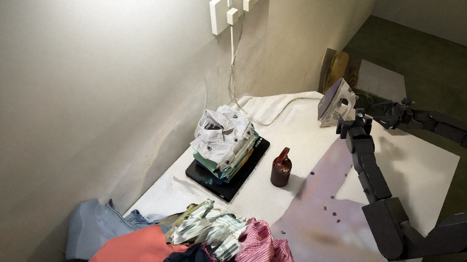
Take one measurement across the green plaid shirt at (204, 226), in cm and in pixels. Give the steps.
Real size ≈ 17.3 cm
Edge pixels: (184, 219), (239, 238)
Apparent size = sqrt((239 - 184)^2 + (238 - 219)^2) = 58 px
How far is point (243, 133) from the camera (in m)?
1.20
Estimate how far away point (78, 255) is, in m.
0.87
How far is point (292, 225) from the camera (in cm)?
117.0
